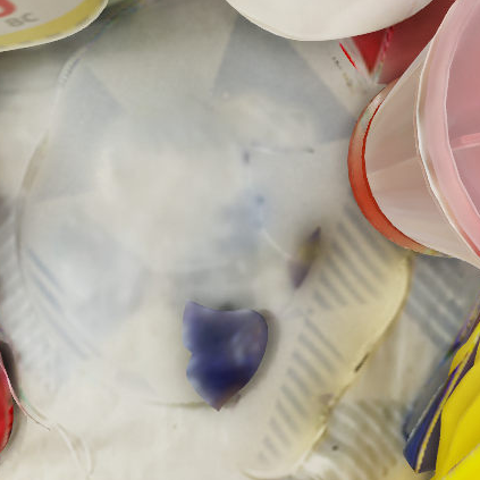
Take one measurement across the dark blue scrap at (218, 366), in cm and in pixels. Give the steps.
Actual span ≈ 4.3 cm
Edge pixels: (213, 408), (227, 310)
Span in the image = sqrt((227 - 213)^2 + (408 - 310)^2) = 99 px
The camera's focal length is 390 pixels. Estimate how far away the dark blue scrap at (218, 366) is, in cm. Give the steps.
Distance from the camera = focal length * actual span / span in the image = 390 * 4.3 / 99 = 16.9 cm
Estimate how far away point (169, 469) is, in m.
0.168
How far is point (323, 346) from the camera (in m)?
0.165
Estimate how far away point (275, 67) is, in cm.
16.1
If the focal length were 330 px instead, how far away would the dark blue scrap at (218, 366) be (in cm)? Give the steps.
Distance from the camera = focal length * actual span / span in the image = 330 * 4.3 / 99 = 14.3 cm
